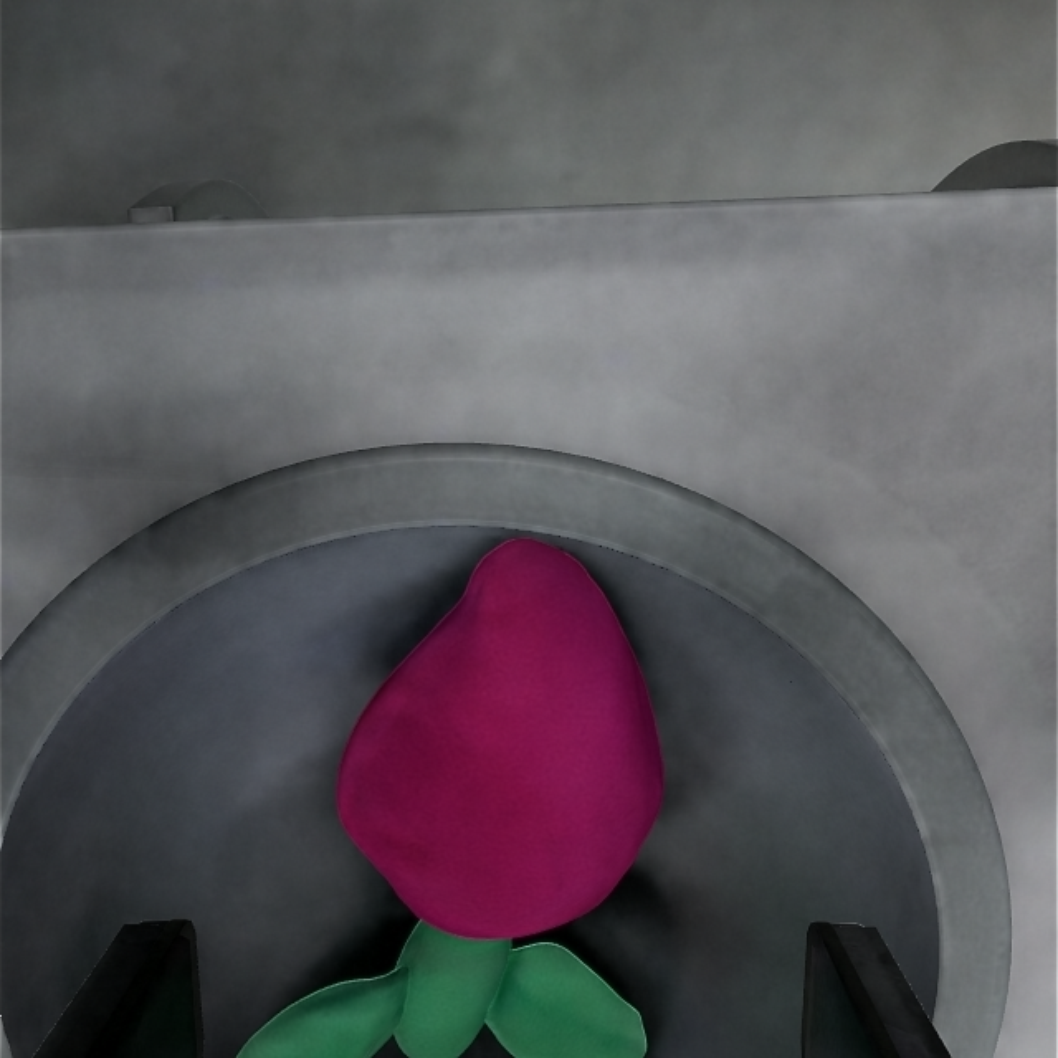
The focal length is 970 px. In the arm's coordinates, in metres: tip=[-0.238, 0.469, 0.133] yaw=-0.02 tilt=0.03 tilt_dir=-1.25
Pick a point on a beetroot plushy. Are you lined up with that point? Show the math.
Beetroot plushy: at (500, 837)
Where the gripper would land: (505, 786)
Gap right in the picture ≈ -0.001 m
Gap up in the picture ≈ -0.009 m
Picture right, in the arm's axes = (cos(yaw), sin(yaw)) = (cos(-0.02), sin(-0.02)) = (1.000, -0.020)
Picture up, in the arm's axes = (-sin(yaw), cos(yaw)) = (0.020, 1.000)
Move = gap right × picture right + gap up × picture up = -0.001 × (1.000, -0.020) + (-0.009) × (0.020, 1.000) = (-0.001, -0.009) m
Goal = tip + move = (-0.238, 0.469) + (-0.001, -0.009) = (-0.239, 0.460) m
Length of the move = √((-0.001)² + (-0.009)²) = 0.009 m
Lined up (within 0.02 m)? 0.009 < 0.02, so yes
